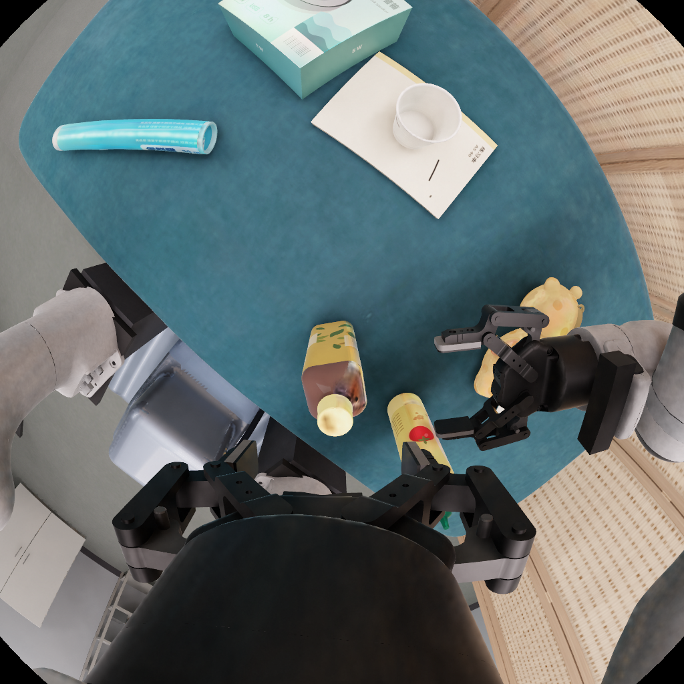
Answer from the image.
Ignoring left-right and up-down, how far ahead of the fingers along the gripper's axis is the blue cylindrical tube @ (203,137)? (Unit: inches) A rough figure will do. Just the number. 5
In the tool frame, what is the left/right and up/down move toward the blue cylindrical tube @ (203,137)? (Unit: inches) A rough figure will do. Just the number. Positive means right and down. [-6, -12]
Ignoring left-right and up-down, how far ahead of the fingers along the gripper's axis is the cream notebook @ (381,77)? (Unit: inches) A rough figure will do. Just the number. 5
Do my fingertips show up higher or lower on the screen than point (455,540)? higher
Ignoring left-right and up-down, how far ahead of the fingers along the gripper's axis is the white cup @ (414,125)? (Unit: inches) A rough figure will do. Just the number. 6
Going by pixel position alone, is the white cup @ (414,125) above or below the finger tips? above
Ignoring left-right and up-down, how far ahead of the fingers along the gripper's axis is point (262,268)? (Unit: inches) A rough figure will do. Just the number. 9
